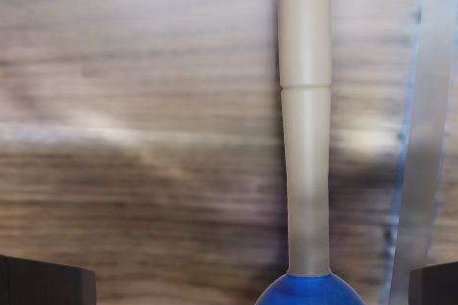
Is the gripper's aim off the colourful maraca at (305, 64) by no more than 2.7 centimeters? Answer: No.
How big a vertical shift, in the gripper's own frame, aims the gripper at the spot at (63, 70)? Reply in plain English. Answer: Offset is 5.9 centimeters up.
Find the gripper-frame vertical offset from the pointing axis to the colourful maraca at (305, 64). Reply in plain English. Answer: It's 6.1 centimeters up.
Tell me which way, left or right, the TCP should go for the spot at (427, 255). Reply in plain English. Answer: Right for the spot at (427, 255).
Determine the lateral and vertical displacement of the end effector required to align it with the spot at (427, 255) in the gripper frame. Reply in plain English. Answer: Move the gripper 7.3 centimeters right and 1.9 centimeters down.
